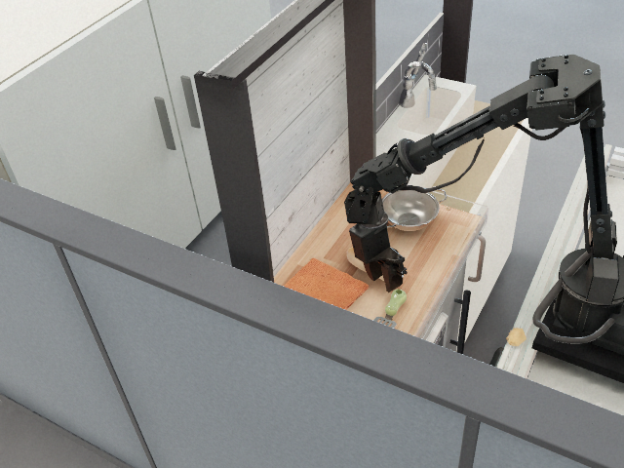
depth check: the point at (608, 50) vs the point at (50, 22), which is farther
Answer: the point at (608, 50)
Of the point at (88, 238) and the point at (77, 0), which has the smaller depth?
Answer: Pretty sure it's the point at (88, 238).
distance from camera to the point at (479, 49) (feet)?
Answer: Maybe 8.6 ft.
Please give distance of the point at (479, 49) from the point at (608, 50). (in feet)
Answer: Best guess: 1.5 ft.
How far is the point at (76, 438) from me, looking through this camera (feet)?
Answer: About 4.8 ft.
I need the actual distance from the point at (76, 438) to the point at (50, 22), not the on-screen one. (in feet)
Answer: Around 2.8 ft, point to point.
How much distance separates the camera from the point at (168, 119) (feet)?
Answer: That's 5.2 ft.
